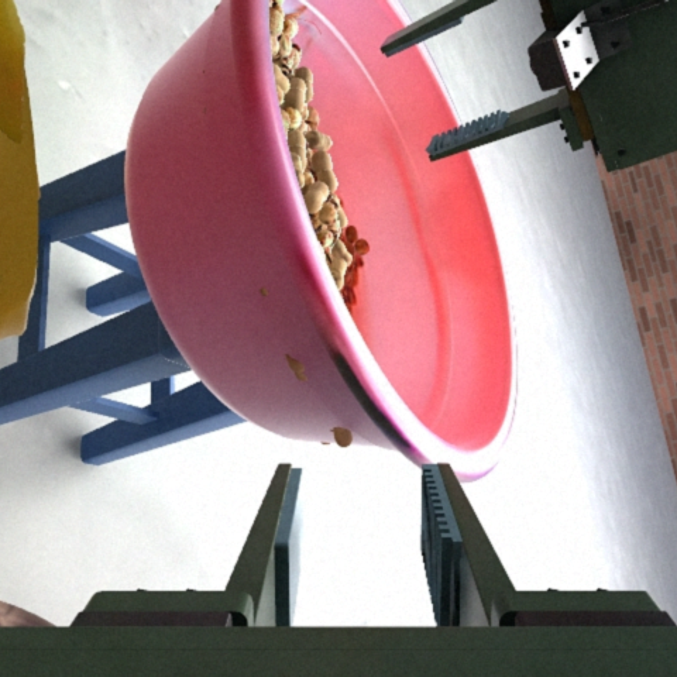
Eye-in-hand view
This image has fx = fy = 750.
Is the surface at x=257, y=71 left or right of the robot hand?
Left.
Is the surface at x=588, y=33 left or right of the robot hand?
Right.
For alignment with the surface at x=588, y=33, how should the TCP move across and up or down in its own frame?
Right: 117 mm / up: 164 mm.
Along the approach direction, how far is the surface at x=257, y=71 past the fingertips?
192 mm.
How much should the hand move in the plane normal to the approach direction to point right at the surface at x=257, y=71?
Left: 49 mm / up: 142 mm.
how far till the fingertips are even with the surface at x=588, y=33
213 mm.
